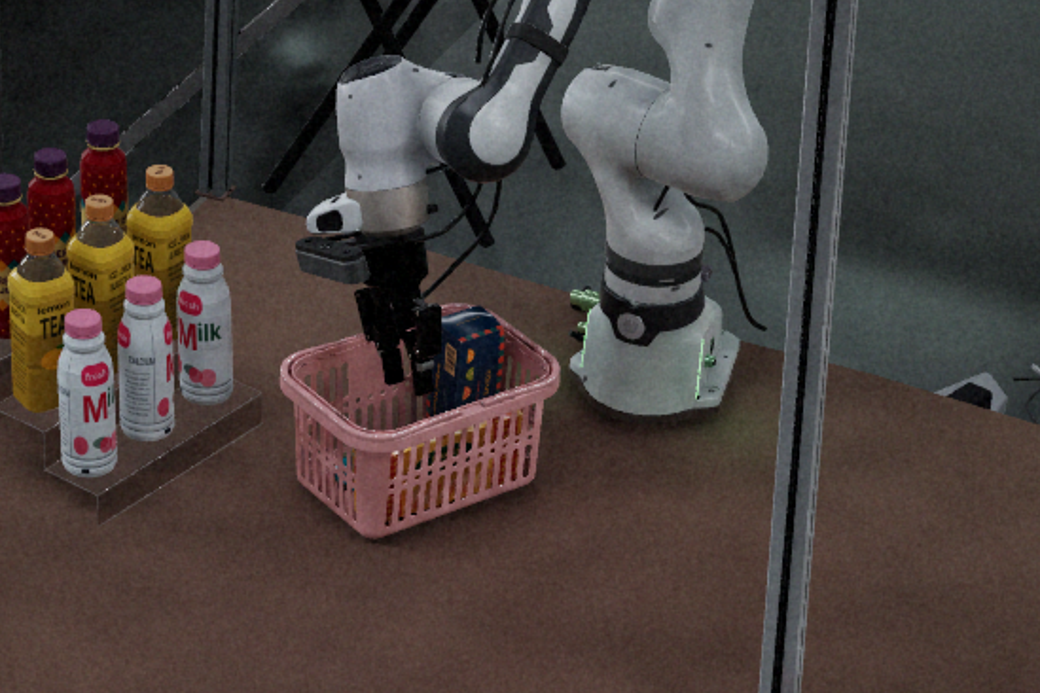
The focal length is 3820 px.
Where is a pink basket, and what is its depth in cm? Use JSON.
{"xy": [368, 364], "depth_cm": 430.1}
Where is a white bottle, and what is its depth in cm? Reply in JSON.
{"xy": [144, 362], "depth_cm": 422.2}
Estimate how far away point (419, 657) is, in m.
4.020
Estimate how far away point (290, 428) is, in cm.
439.7
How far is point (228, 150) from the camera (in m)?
4.842
